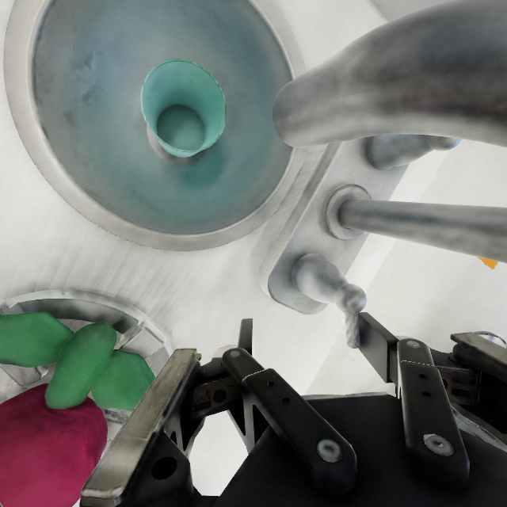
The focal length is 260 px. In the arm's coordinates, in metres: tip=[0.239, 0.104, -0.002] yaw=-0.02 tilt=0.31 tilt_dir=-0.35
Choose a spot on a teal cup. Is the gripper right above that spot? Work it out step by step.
Teal cup: at (196, 109)
Where the gripper would land: (278, 300)
Gap right in the picture: about -0.040 m
Gap up in the picture: about 0.145 m
Picture right, in the arm's axes = (cos(yaw), sin(yaw)) = (cos(-0.02), sin(-0.02)) = (1.000, -0.020)
Picture up, in the arm's axes = (-sin(yaw), cos(yaw)) = (0.020, 1.000)
Move = gap right * picture right + gap up * picture up = -0.040 * (1.000, -0.020) + 0.145 * (0.020, 1.000) = (-0.037, 0.146) m
Target = tip + move = (0.239, 0.104) + (-0.037, 0.146) = (0.202, 0.250) m
Distance to move = sqrt((-0.037)^2 + 0.146^2) = 0.151 m
Lined up (within 0.02 m)? 0.151 >= 0.02, so no
